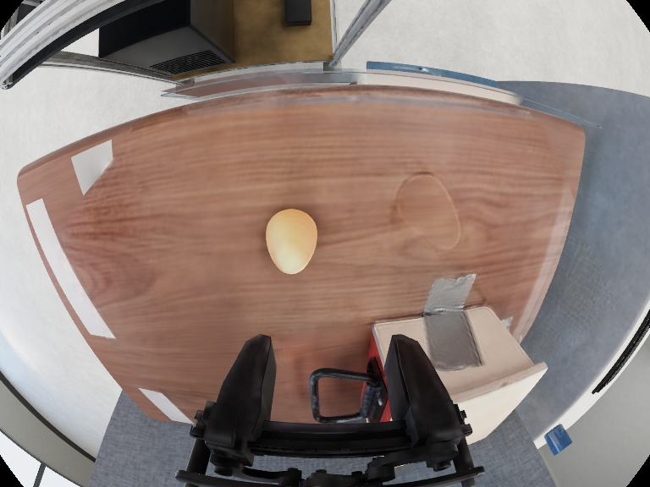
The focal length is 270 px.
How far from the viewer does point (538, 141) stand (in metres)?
0.17

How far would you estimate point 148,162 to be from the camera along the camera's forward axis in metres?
0.15

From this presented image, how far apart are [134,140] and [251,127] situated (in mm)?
85

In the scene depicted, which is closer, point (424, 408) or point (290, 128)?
point (424, 408)

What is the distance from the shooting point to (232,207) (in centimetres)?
17.0

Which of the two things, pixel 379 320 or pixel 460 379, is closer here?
pixel 460 379

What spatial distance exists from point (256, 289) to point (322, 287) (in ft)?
0.17

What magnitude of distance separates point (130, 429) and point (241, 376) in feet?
1.38

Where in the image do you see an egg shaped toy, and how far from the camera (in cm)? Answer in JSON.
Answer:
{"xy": [283, 246], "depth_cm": 14.5}

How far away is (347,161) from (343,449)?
15.3 cm

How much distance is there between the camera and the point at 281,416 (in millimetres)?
296

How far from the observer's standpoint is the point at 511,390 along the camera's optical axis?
154 mm

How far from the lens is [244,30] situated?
18.27 inches

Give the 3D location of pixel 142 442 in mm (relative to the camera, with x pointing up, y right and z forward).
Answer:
(-306, -280, 260)

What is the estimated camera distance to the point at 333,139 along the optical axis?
6.18 inches

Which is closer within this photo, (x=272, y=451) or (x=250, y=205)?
(x=272, y=451)

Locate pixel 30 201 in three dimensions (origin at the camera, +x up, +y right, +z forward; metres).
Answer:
(0.039, -0.276, 0.138)

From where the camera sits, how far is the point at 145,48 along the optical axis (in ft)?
0.86
